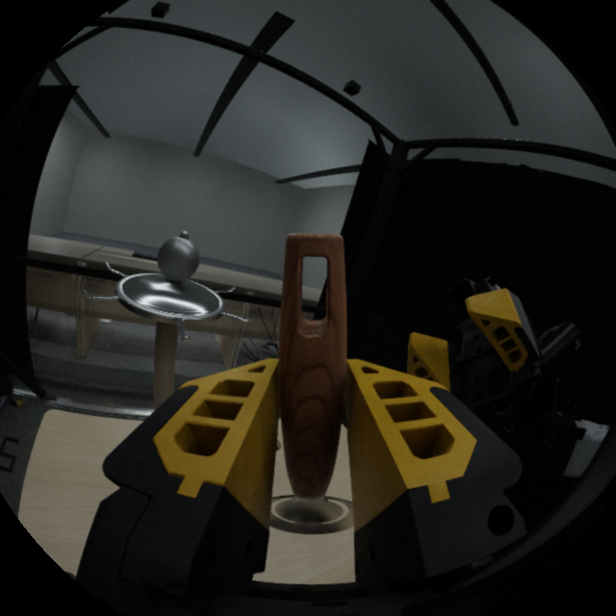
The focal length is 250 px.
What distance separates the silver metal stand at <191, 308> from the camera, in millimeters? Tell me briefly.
That's 148 mm.
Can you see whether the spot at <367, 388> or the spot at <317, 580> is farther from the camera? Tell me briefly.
My answer is the spot at <317, 580>.
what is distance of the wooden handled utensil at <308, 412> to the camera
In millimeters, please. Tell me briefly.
The wooden handled utensil at <308, 412> sits about 78 mm away.
